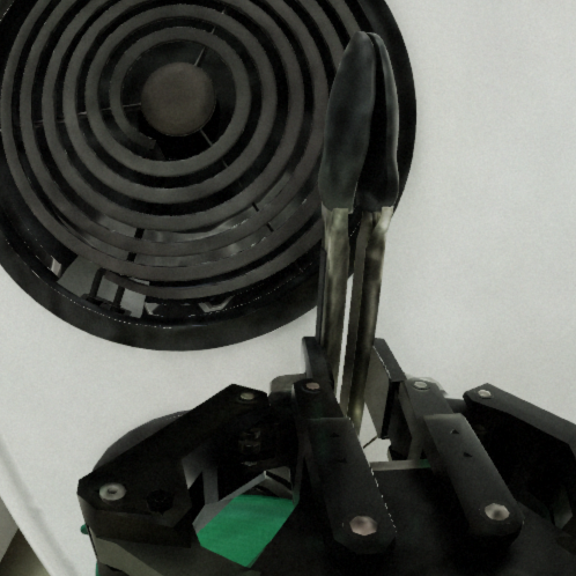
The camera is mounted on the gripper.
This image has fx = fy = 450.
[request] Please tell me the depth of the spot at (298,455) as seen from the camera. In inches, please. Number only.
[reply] 4.1
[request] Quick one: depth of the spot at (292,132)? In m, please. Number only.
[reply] 0.203
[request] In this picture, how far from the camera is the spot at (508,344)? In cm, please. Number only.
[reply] 25.9
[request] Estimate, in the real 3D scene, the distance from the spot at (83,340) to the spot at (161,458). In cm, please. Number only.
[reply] 16.4
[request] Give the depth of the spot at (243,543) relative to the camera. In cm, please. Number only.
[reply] 25.8
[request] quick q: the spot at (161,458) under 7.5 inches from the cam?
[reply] yes
